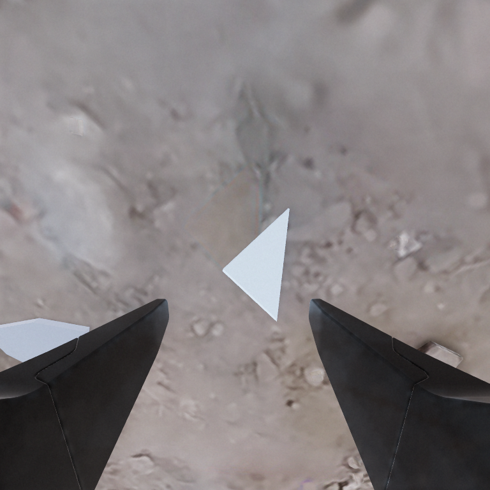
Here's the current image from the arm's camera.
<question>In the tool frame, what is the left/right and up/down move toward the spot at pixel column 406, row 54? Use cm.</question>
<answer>right by 8.4 / up by 11.6</answer>
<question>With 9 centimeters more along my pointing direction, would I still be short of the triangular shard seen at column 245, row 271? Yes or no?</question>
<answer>no</answer>
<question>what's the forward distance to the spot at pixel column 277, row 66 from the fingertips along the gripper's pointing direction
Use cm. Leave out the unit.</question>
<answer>4.8</answer>
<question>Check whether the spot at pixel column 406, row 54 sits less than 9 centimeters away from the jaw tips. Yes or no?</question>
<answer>no</answer>
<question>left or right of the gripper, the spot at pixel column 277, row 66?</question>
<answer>right</answer>
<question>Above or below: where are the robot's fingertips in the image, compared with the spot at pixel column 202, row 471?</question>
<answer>above</answer>
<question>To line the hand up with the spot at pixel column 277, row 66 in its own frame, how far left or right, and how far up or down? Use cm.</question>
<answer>right by 1.9 / up by 11.2</answer>
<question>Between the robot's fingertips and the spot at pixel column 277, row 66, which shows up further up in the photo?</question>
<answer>the spot at pixel column 277, row 66</answer>
